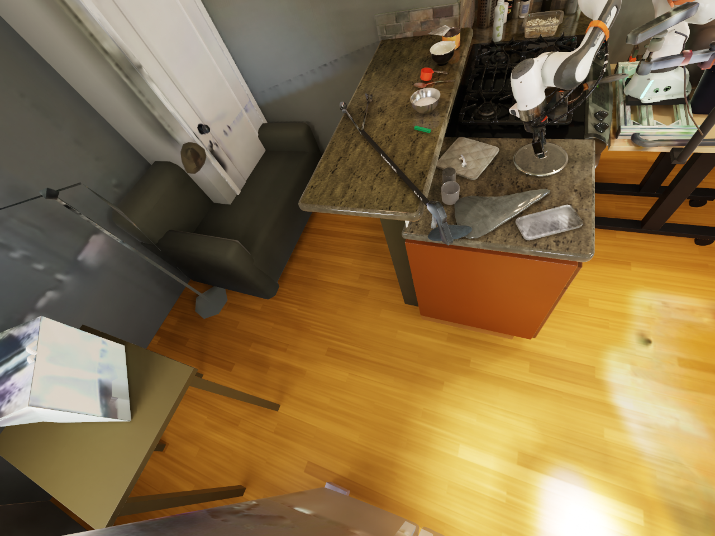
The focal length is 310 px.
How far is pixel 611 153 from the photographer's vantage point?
2289 millimetres

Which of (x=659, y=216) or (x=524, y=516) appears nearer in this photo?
(x=524, y=516)

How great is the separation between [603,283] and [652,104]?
953mm

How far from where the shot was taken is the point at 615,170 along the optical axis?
2.21m

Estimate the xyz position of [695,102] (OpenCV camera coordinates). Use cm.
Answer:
(138.1, -67.8, 128.7)

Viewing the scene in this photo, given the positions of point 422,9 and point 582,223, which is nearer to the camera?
point 582,223

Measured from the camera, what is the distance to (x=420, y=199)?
1088mm

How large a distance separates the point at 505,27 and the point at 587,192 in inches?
51.56

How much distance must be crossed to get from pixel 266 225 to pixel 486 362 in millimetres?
1633

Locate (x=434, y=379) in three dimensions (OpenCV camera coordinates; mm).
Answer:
(443, 639, 1803)

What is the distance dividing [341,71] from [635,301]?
220.0cm

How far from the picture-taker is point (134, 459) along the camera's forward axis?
1113 mm

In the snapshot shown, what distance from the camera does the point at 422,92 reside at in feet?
4.37

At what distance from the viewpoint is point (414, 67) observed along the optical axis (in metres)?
1.52

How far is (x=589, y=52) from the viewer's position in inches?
36.88

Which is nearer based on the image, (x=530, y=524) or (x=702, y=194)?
(x=530, y=524)

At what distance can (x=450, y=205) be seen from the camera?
1.26 m

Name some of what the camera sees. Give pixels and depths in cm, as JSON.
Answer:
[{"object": "beige pot holder", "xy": [484, 155], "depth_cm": 134.2}, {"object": "stovetop grate", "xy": [572, 39], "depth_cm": 153.8}, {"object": "mixing bowl", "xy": [423, 104], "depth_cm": 130.7}, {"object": "glass pan lid", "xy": [559, 159], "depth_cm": 121.9}, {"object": "grey cloth", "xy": [489, 209], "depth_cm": 117.5}]
